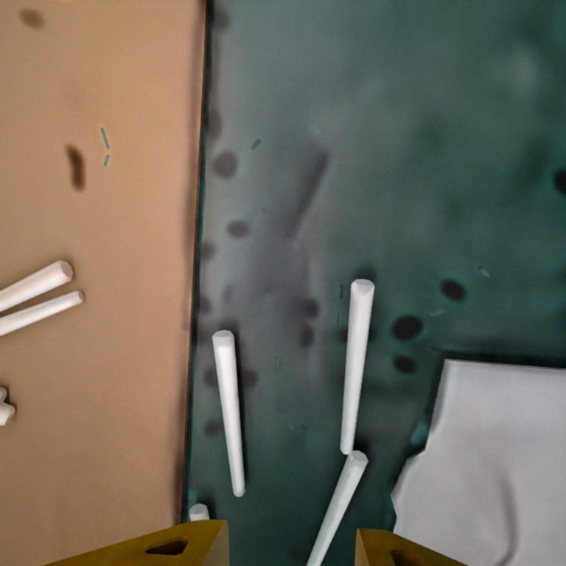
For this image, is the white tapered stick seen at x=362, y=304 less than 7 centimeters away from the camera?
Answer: no
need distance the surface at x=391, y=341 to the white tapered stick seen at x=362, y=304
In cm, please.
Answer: about 1.7 centimeters
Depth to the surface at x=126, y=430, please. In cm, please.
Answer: about 15.8 centimeters
